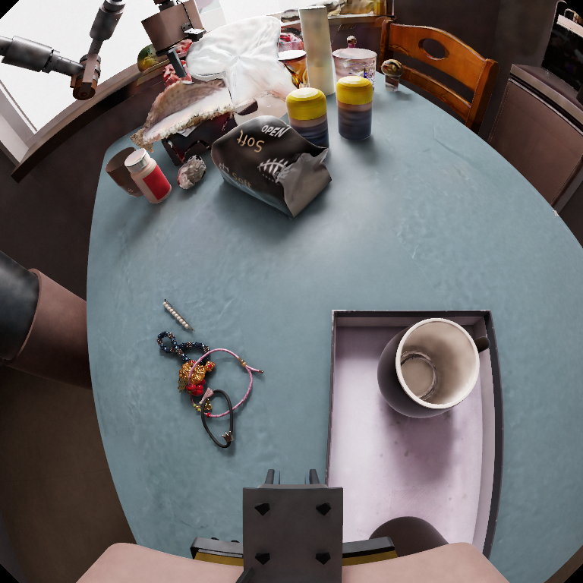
Q1. Which way should the end effector shift to line up with the short round black mug near 453,371, left or right? Answer in a sentence.
A1. Relative to the gripper, the short round black mug near 453,371 is on the right.

Q2. Could you tell me how far to the left or right the black soft package is from the fingers? Answer in a sentence.
A2. Seen from the wrist camera, the black soft package is offset from the fingertips by 15mm to the left.

Q3. Say whether the arm needs to shift left or right to align with the surface at 191,210. Answer in a sentence.
A3. In the photo, the surface at 191,210 is found to the left of the gripper.

Q4. Distance from the jaw tips to the black soft package along the approach axis? Answer in a sentence.
A4. Only counting the approach direction, the black soft package is forward of the fingertip plane by 146mm.

